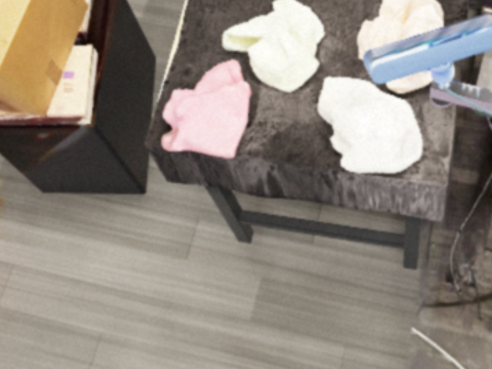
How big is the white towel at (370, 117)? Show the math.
Real span ≈ 17.7 cm
Edges: (370, 82), (370, 171)
Apparent span = 171 − 82 = 89 px
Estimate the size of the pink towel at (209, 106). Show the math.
Real span ≈ 16.0 cm
Edges: (169, 101), (247, 111)
Apparent span = √((247 − 169)² + (111 − 101)²) = 79 px
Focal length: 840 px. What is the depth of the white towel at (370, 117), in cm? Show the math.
Distance = focal length × real span / apparent span = 840 × 17.7 / 89 = 167.1 cm
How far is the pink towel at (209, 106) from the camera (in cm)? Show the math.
Distance = focal length × real span / apparent span = 840 × 16.0 / 79 = 170.1 cm
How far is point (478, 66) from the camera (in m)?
1.86
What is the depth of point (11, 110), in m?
2.06
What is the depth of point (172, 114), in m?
1.64
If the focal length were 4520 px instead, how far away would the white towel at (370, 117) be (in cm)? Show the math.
Distance = focal length × real span / apparent span = 4520 × 17.7 / 89 = 898.9 cm
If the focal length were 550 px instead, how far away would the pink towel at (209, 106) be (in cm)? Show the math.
Distance = focal length × real span / apparent span = 550 × 16.0 / 79 = 111.4 cm
